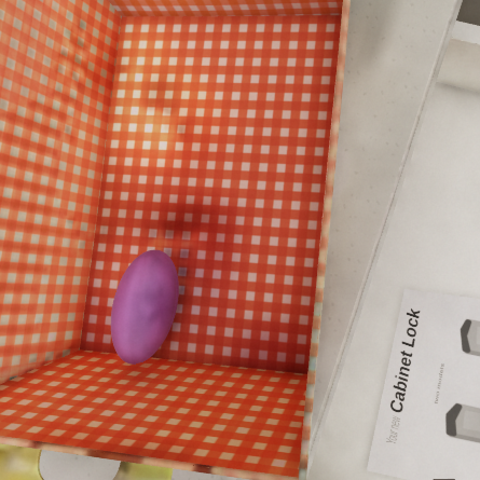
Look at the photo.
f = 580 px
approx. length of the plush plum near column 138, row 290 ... 60 mm.
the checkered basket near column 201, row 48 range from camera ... 361 mm.
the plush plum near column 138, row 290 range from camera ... 297 mm.
